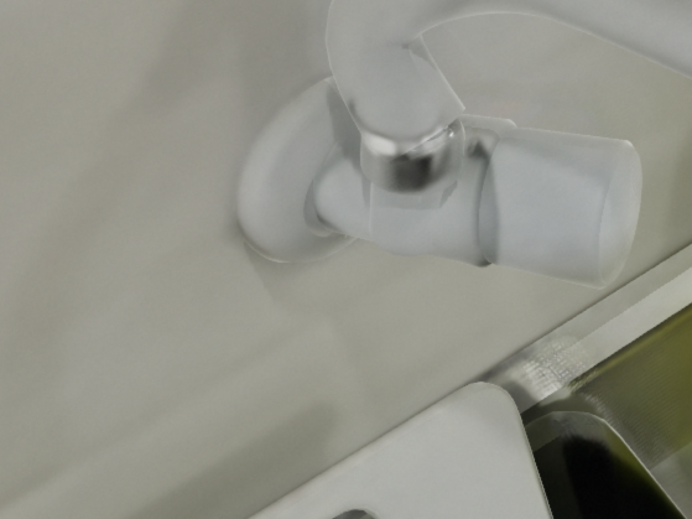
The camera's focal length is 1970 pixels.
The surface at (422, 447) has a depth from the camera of 61.7cm.
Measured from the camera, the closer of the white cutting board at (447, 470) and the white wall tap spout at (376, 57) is the white wall tap spout.
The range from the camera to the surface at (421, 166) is 50.4cm.
